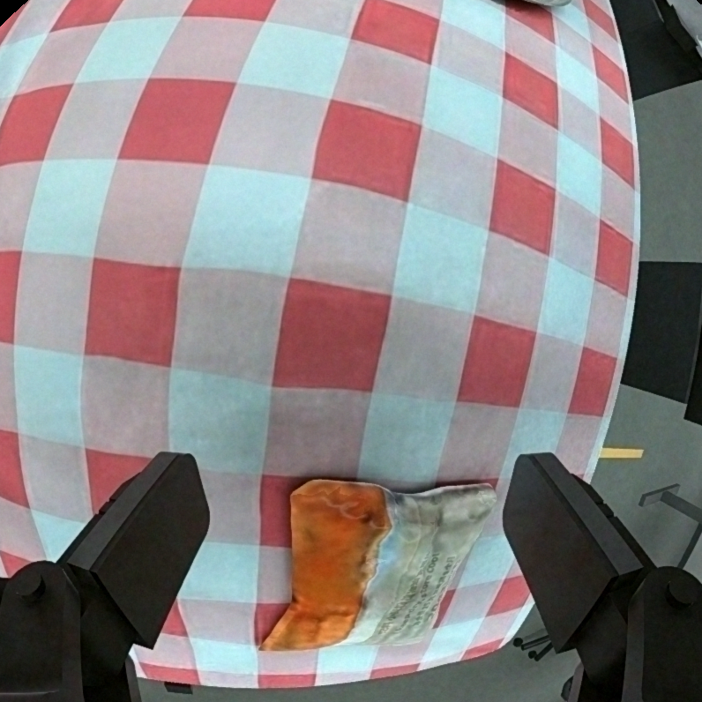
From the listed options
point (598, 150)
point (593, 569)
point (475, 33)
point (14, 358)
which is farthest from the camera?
point (598, 150)

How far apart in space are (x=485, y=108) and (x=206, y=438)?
0.201 m

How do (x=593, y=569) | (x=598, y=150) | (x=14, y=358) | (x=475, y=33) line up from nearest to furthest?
(x=593, y=569)
(x=14, y=358)
(x=475, y=33)
(x=598, y=150)

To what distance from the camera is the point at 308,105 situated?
0.122 metres

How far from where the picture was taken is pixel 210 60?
109mm

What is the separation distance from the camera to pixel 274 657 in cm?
15.4

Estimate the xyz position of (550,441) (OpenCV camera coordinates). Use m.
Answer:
(0.115, 0.050, 0.176)

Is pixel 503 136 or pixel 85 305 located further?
pixel 503 136

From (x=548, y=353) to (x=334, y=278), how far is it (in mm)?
118

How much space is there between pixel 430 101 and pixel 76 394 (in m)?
0.200

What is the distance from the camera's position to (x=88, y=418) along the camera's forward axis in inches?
4.62

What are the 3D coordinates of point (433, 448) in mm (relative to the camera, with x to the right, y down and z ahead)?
(38, 45, 156)

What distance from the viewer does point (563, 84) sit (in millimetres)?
149

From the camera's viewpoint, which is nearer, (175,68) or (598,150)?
(175,68)

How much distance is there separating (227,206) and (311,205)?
0.033 metres

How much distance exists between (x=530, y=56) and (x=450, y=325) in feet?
0.595

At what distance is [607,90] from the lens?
0.158 meters

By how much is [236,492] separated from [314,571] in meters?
0.051

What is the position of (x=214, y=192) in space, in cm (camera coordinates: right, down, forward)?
(-5.2, -6.2, 12.0)

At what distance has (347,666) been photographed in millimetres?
168

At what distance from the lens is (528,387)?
166 mm

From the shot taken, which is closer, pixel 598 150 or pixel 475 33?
pixel 475 33

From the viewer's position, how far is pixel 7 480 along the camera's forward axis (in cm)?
10.7
